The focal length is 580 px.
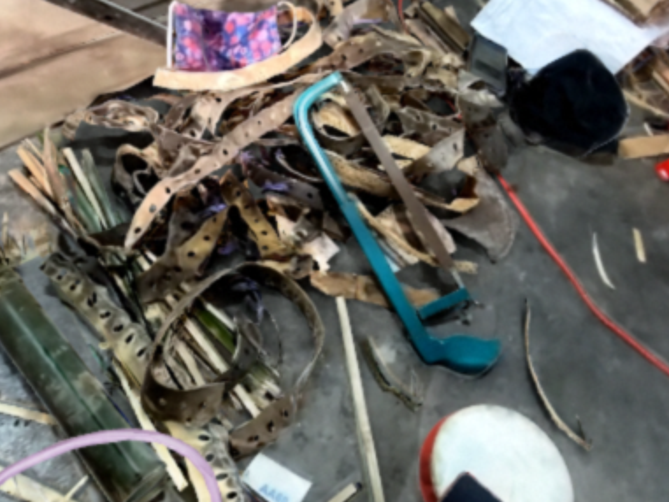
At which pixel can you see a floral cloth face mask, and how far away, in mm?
(251, 30), 829 mm

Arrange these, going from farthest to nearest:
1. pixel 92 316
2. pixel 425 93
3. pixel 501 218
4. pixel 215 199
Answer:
pixel 425 93, pixel 501 218, pixel 215 199, pixel 92 316

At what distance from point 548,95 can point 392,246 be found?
1.430 ft

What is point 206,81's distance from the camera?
76.5 cm

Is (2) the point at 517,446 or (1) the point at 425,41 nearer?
(2) the point at 517,446

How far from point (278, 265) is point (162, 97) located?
278 mm

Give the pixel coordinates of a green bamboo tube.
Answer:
(83,411)

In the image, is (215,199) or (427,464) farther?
(215,199)

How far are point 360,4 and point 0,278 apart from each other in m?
0.73

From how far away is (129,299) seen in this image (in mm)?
682

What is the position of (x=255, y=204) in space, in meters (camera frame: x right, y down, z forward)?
(-0.109, -0.064, 0.796)

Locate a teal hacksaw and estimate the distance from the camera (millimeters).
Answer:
[473,351], 785 millimeters

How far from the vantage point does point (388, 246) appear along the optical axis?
2.842 feet

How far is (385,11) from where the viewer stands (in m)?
1.08

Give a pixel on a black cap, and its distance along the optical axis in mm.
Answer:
(583, 93), 1045 mm

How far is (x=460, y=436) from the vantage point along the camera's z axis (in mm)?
679

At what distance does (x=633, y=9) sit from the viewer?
1124mm

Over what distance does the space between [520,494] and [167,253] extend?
0.49 metres

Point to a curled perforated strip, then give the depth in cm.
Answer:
(148, 390), 59.4 cm

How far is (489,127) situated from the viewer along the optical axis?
0.99m

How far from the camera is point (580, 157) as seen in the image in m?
1.11

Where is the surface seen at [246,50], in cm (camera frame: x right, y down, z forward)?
(-12.5, -28.6, 82.0)
